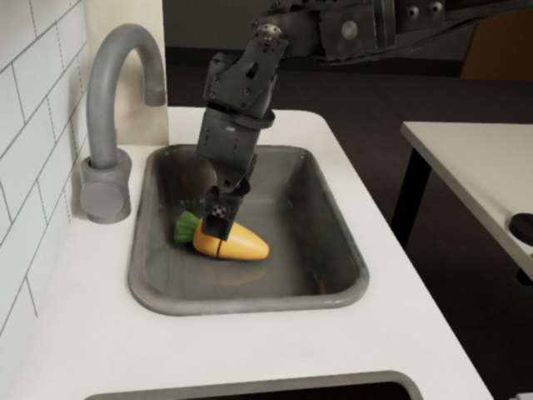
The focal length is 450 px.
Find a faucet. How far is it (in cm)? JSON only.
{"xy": [104, 205], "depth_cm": 36.0}
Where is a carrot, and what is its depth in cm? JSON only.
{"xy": [239, 247], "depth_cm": 42.1}
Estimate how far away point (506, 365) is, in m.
0.978
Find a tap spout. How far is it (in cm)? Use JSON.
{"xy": [98, 88], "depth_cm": 32.8}
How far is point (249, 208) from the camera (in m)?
0.512
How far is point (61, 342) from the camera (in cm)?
27.5
